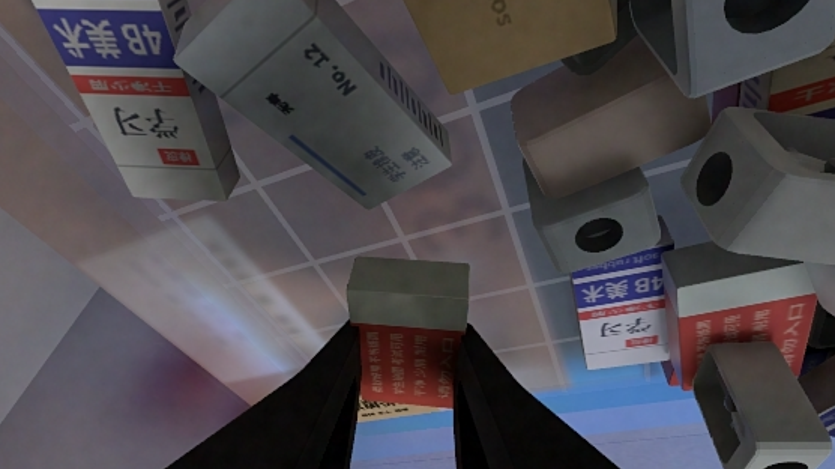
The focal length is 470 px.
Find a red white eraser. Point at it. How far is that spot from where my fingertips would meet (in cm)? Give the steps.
Where the fingertips would meet: pixel (409, 337), depth: about 12.1 cm
Red white eraser: pixel (388, 301), depth: about 10.2 cm
Ahead = object depth - fingertip depth = 10.2 - 12.1 = -1.9 cm
Right of the fingertips: about -0.5 cm
Down from the fingertips: about -1.0 cm
Straight-line distance = sqrt(ahead^2 + right^2 + down^2) = sqrt((-1.9)^2 + (-0.5)^2 + (-1.0)^2) = 2.2 cm
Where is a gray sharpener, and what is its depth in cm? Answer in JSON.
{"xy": [769, 164], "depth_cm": 6.2}
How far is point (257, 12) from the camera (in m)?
0.069
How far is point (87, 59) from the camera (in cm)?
8.8
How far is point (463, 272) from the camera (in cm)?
10.5
